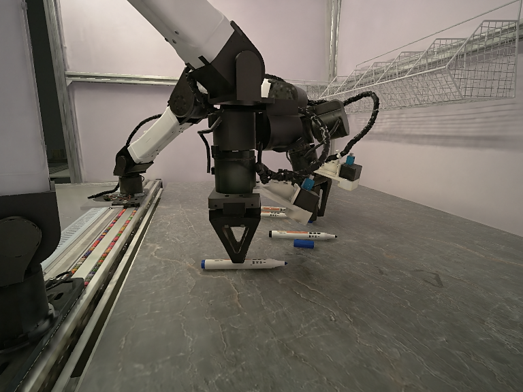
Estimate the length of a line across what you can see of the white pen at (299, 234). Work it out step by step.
Real size: about 12.6 cm
Edge pixels: (269, 233), (337, 236)
Size in the image = sqrt((337 - 269)^2 + (236 - 233)^2) = 68 px
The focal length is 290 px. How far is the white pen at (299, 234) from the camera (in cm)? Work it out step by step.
Distance = focal length * real size / size in the image = 290 * 12.6 / 68 = 53.7 cm
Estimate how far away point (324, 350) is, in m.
0.27
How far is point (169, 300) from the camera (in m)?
0.35
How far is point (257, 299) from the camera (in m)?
0.35
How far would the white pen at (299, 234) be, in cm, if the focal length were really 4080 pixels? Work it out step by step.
Distance = focal length * real size / size in the image = 4080 * 12.6 / 68 = 756.0 cm
